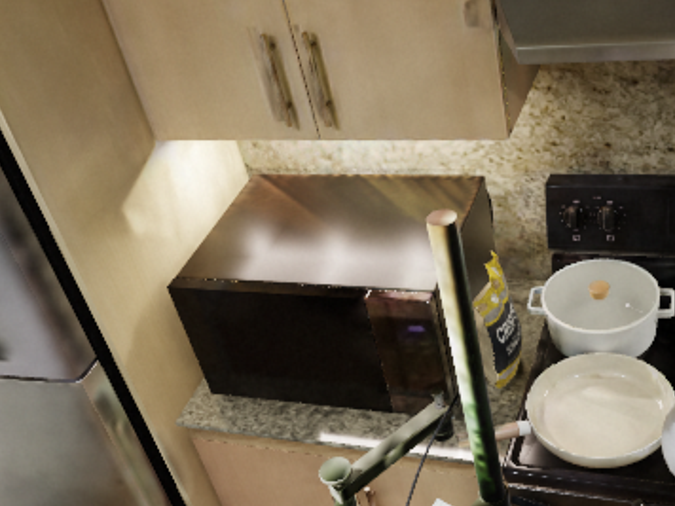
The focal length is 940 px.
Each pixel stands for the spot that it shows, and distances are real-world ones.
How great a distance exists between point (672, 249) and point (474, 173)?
49.1cm

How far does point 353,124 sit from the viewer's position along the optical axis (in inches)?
74.69

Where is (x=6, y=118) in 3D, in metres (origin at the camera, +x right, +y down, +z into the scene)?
(-0.591, -0.240, 1.714)

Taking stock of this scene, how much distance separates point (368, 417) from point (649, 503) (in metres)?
0.645

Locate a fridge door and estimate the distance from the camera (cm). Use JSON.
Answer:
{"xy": [84, 503], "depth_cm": 228.1}

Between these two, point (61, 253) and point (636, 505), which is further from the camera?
point (61, 253)

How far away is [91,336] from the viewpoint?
6.620 feet

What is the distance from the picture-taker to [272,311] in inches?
78.89

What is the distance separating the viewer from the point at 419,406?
2024 millimetres

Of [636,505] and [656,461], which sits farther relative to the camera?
[656,461]

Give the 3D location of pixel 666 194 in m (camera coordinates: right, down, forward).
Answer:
(0.701, -0.125, 1.971)

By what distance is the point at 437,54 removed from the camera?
1733 millimetres

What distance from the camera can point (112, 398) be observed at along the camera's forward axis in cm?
208.3

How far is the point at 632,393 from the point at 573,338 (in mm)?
161

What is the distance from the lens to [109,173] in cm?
197.8

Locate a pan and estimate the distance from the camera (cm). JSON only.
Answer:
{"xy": [607, 387], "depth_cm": 190.1}

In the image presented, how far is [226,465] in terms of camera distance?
7.595 feet

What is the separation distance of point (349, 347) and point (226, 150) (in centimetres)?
68.7
